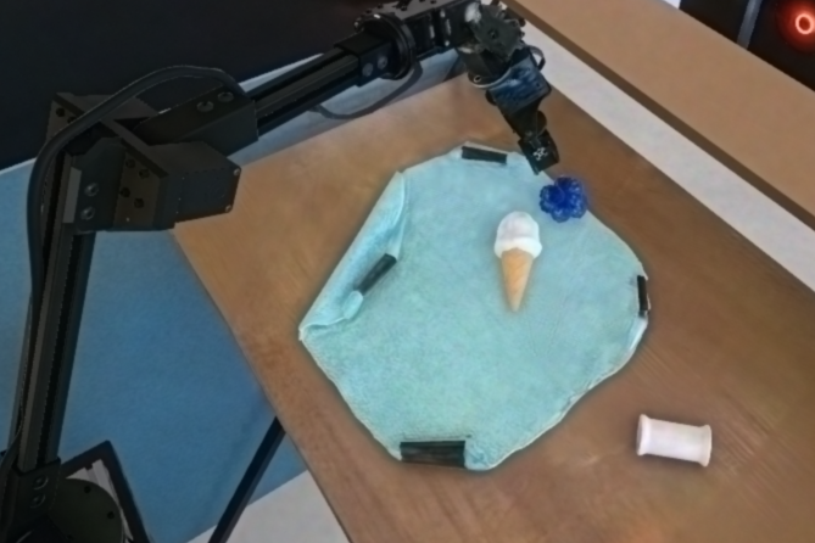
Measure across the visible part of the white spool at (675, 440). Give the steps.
Real size ≈ 5.6 cm
Opposite edges: (637, 434), (711, 446)
Size in pixels = √((711 − 637)² + (446 − 434)²) = 75 px
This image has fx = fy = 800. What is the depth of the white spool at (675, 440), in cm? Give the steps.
Depth = focal length × real size / size in pixels = 800 × 5.6 / 75 = 59.7 cm
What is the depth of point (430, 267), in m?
0.726
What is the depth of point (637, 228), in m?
0.766
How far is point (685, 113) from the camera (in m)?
0.691
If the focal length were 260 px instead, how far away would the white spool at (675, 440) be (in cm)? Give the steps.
Depth = focal length × real size / size in pixels = 260 × 5.6 / 75 = 19.4 cm
